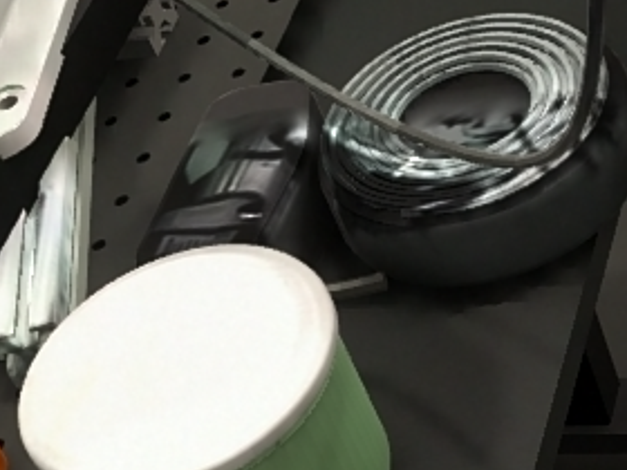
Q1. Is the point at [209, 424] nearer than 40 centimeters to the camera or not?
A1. No.

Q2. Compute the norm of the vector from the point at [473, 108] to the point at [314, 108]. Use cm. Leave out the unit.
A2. 6.5

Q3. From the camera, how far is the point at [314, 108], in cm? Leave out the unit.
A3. 73.8

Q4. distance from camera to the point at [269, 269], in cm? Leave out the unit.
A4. 62.0

